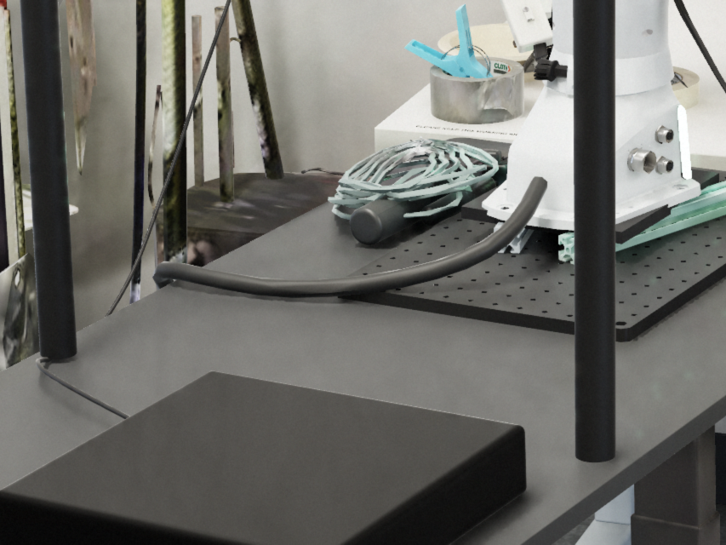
point (54,203) vs the blue clamp at (453,65), which is further away Answer: The blue clamp at (453,65).
How far is point (299,325) from me, looking through this camera, in cm? Answer: ~317 cm.
Distance of point (299,325) relative to the blue clamp at (453,65), in cm? Answer: ~73 cm.
Camera distance of point (154,350), in cm? Answer: ~312 cm.
Estimate depth: point (215,314). Report lengths in cm. Answer: ~320 cm.
What depth would a depth sensor at the camera report for point (502,330), in cm? Answer: ~313 cm.
If you stretched a string from point (154,350) straight to point (502,330), how long would it be, in cm? Answer: ~31 cm.
In this picture, how far from the camera is point (628,294), in cm? Answer: ~317 cm.
